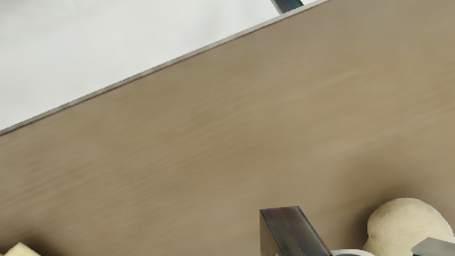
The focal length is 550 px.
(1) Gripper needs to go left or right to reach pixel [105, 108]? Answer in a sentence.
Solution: It's left for pixel [105, 108].
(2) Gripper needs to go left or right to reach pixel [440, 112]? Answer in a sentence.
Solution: It's right for pixel [440, 112].
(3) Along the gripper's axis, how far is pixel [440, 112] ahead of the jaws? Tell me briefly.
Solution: About 6.3cm.
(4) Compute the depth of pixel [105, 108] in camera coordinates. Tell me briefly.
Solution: 21.7cm or so.
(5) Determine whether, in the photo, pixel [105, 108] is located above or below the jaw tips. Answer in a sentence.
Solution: Pixel [105, 108] appears above the jaw tips in the photo.
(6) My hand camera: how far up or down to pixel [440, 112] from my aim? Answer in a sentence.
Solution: Go 2.5cm up.
